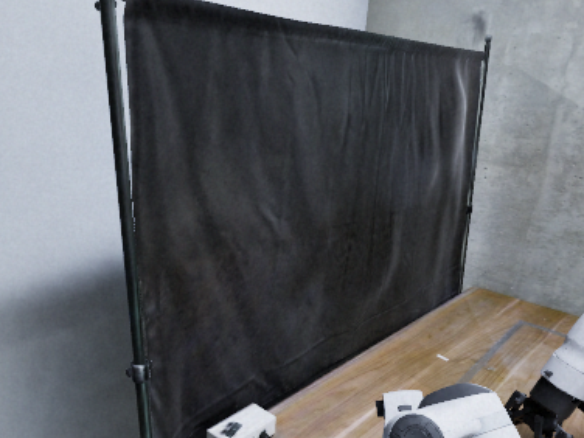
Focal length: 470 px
<question>For this image, determine the depth of the small white box at x=255, y=432. Reply in plain English.</question>
<answer>The depth is 0.94 m.</answer>
<question>I'd like the distance from the camera to the spot at x=50, y=39. Reply in plain English.</question>
<answer>About 1.19 m.</answer>
<question>Of the spot at x=47, y=194 and the spot at x=510, y=309, which sits deeper in the scene? Reply in plain English.</question>
<answer>The spot at x=510, y=309 is further.</answer>
<question>In three-dimensional space, how far apart are the spot at x=97, y=356 and the small white box at x=255, y=432? Reply in plain English.</question>
<answer>My estimate is 0.77 m.</answer>
<question>For this image, determine the depth of the spot at x=33, y=320. Reply in plain English.</question>
<answer>It's about 1.28 m away.</answer>
